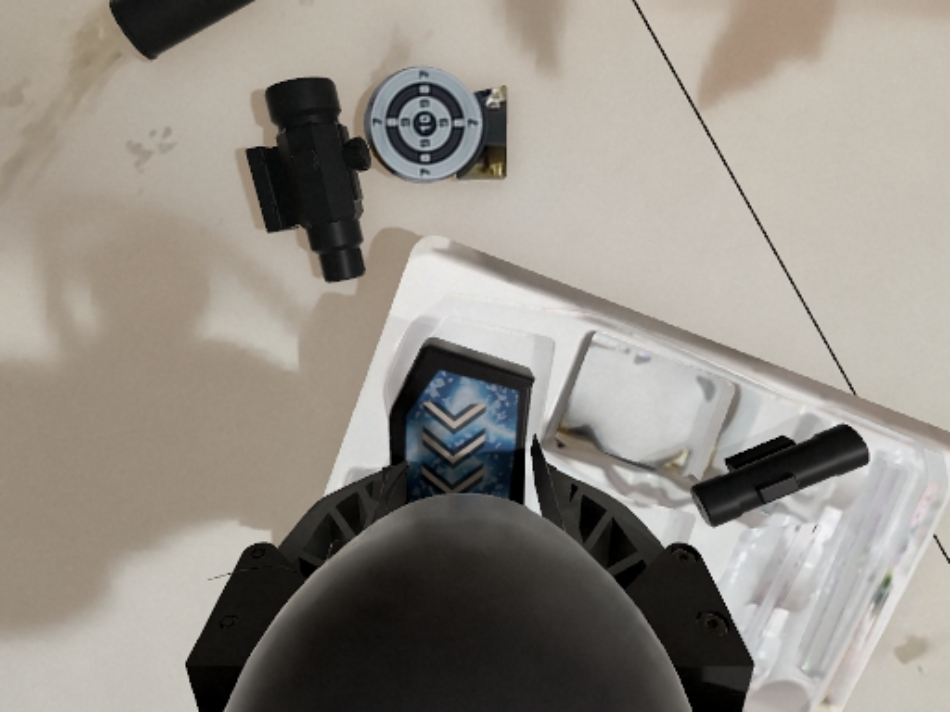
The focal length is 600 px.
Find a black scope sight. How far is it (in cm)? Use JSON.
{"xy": [323, 188], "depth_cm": 22.9}
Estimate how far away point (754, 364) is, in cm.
22.9
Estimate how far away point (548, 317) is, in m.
0.24
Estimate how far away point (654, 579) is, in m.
0.12
